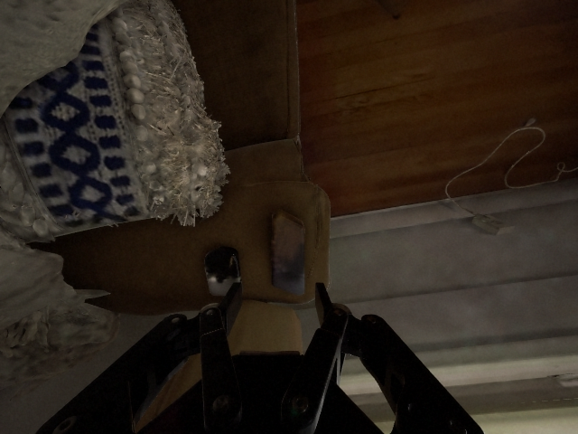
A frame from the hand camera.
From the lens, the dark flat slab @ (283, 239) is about 224 mm away.
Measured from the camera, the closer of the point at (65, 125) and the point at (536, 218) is the point at (65, 125).
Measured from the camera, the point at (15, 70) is 159 mm away.
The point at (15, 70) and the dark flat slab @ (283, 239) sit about 297 mm from each other.
